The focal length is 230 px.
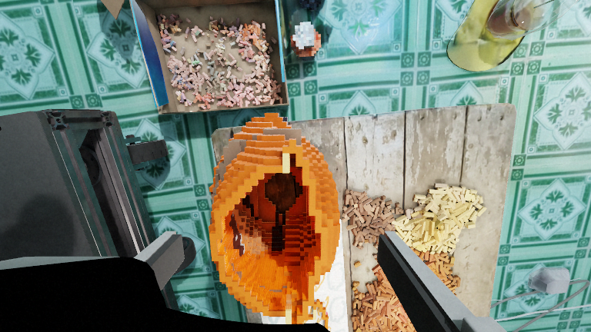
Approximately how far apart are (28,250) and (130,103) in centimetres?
44.0

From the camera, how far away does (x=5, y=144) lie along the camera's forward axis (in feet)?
1.034

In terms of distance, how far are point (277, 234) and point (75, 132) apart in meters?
0.357

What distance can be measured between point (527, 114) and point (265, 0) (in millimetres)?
811

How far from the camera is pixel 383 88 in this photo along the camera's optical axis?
654mm

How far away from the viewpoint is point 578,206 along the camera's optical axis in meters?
0.748

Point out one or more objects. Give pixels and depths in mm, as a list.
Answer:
- cardboard box (155, 56): 551 mm

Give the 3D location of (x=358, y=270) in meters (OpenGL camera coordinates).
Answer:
(0.120, -0.201, -0.441)

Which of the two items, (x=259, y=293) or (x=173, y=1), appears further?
(x=173, y=1)

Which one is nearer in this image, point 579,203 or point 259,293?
point 259,293

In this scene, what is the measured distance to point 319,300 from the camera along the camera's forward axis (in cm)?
44.8

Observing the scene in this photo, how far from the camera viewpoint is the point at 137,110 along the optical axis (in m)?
0.663

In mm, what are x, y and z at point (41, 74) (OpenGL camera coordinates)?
(-711, 256, -646)

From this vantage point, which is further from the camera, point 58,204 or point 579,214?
point 579,214

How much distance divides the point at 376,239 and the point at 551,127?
71.3 cm

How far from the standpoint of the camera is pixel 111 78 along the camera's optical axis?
64.1 cm

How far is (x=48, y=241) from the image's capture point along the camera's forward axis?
1.144ft

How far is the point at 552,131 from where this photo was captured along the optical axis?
0.688 meters
